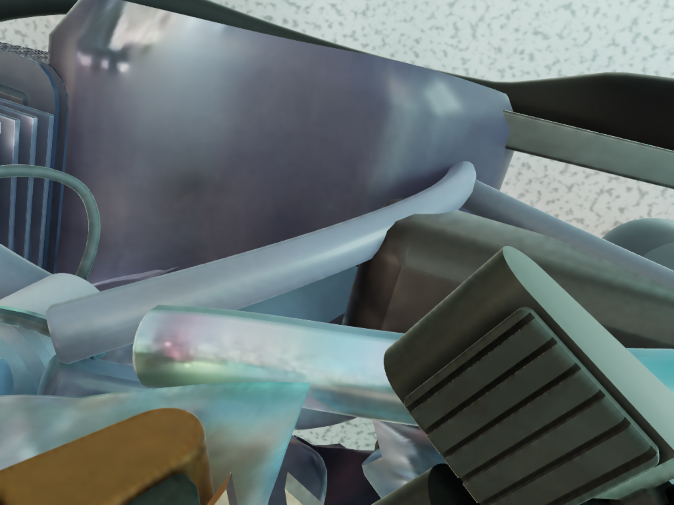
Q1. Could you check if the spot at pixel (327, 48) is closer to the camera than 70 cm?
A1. Yes.

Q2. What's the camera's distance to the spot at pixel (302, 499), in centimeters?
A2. It's 7.6 cm away.

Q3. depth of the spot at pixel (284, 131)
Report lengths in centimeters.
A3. 34.7 cm from the camera.

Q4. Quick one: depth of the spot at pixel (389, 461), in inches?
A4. Close to 6.7 in.

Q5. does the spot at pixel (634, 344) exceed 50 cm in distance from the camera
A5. No.

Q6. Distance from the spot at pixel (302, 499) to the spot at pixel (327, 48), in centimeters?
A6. Around 31.5 cm.

